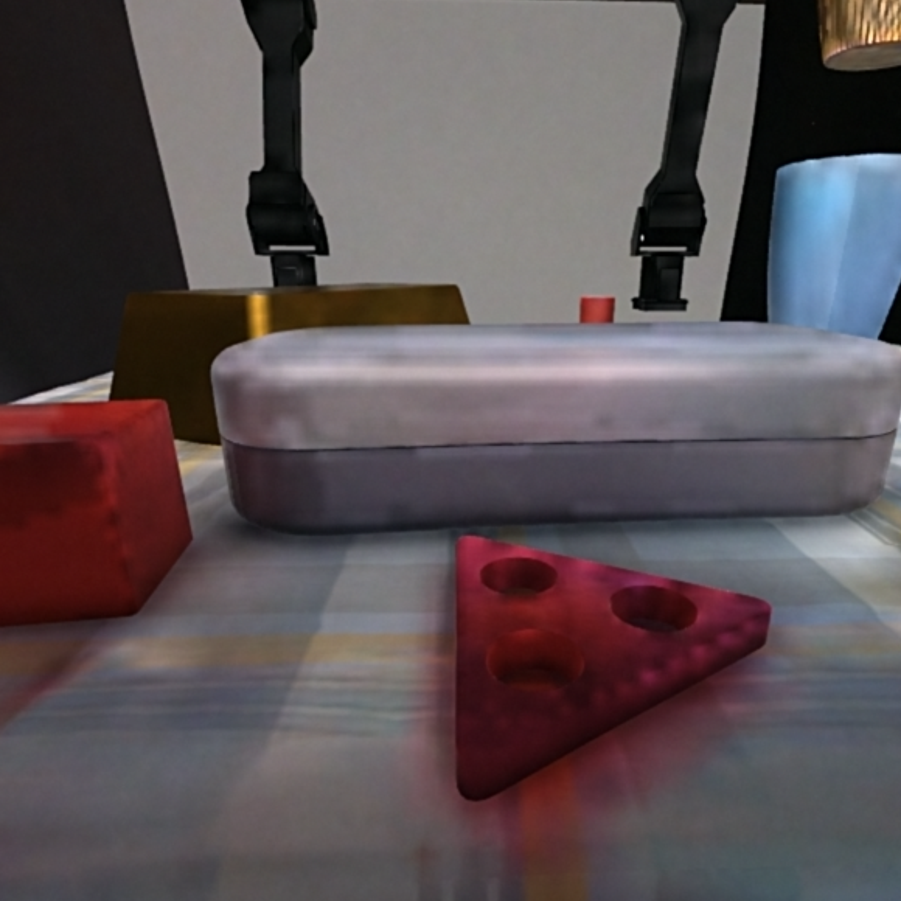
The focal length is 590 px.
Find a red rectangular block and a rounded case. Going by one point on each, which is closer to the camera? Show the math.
Red rectangular block: at (34, 493), depth ~ 8.7 cm
Rounded case: at (631, 424), depth ~ 12.1 cm
Comparison: 8.7 < 12.1
Answer: red rectangular block
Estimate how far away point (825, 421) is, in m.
0.125
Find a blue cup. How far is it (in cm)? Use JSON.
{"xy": [820, 258], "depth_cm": 32.0}
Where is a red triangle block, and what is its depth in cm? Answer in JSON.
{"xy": [581, 611], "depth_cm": 8.6}
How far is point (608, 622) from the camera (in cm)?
8.4
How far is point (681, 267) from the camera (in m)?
0.801
